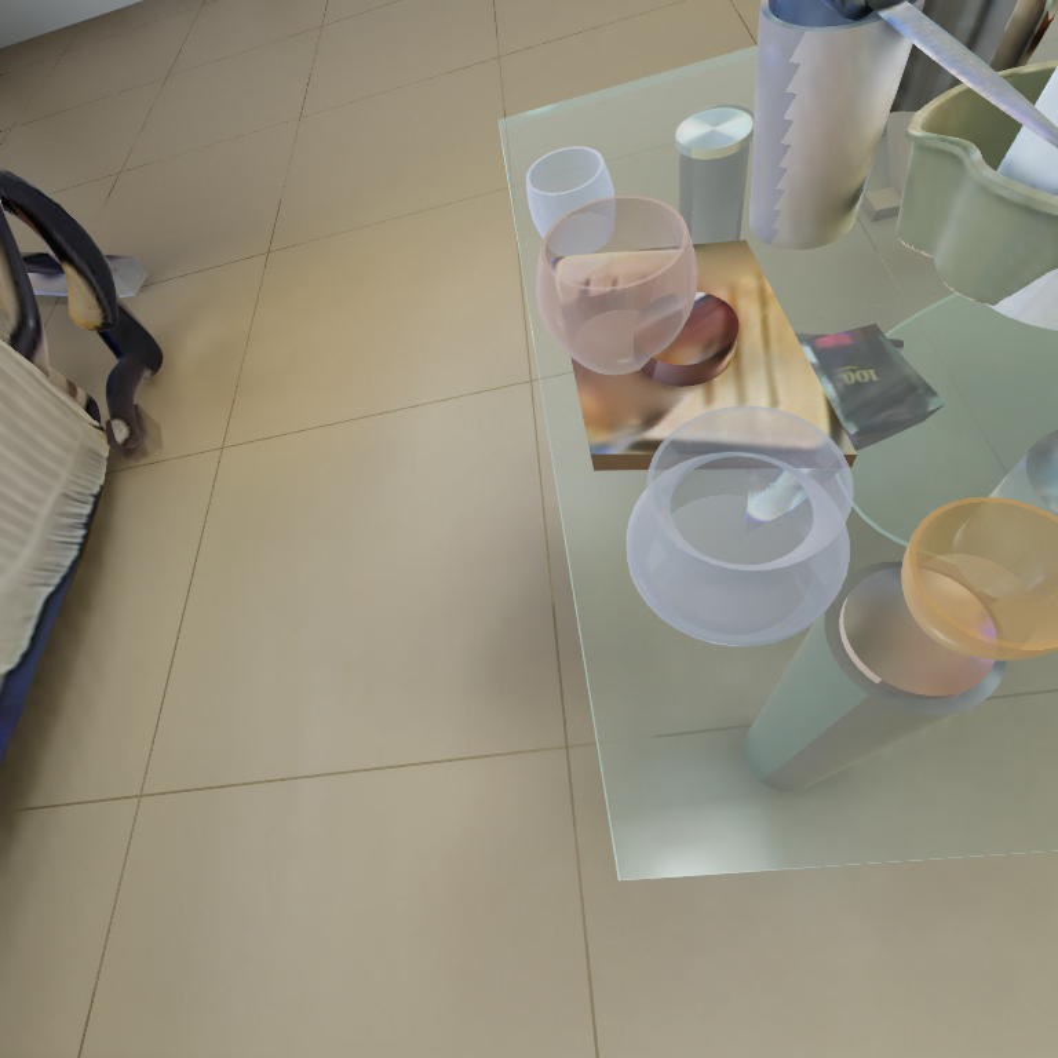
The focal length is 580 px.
In reality, the translucent pink container at column 609, row 299 is 9 cm wide.
The clear glass container at column 739, row 550 is approximately 10 cm in width.
The physical length of the translucent pink container at column 609, row 299 comes to roughly 12 cm.
The distance between the camera and the black handled knife at column 974, row 69 comes out to 26 cm.
